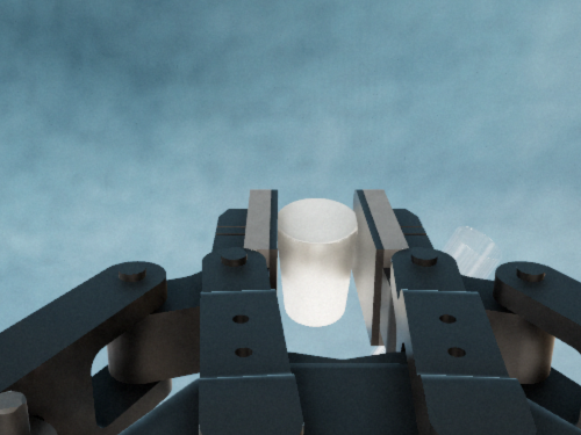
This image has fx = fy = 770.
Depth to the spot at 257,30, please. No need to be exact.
10 in
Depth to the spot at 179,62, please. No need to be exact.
10 in
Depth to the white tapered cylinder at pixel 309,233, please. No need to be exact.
7 in
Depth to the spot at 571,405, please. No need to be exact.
5 in
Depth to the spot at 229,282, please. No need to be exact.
5 in
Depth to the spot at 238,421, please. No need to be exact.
3 in
